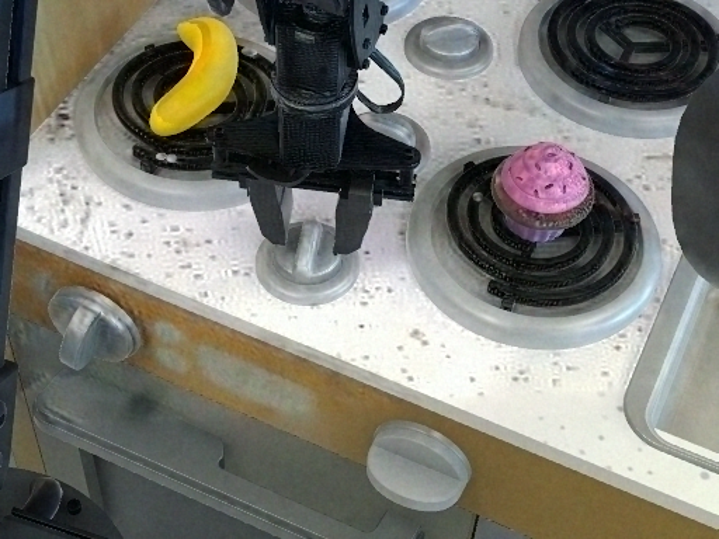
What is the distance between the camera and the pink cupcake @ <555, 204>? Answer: 640 mm
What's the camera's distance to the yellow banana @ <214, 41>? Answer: 718 mm
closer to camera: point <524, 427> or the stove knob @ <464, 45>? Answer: point <524, 427>
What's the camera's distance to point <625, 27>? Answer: 790 mm
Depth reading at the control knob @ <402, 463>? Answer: 667 mm
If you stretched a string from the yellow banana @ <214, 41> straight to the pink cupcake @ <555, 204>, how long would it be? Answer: 214 mm
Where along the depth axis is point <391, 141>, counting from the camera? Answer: 619 mm
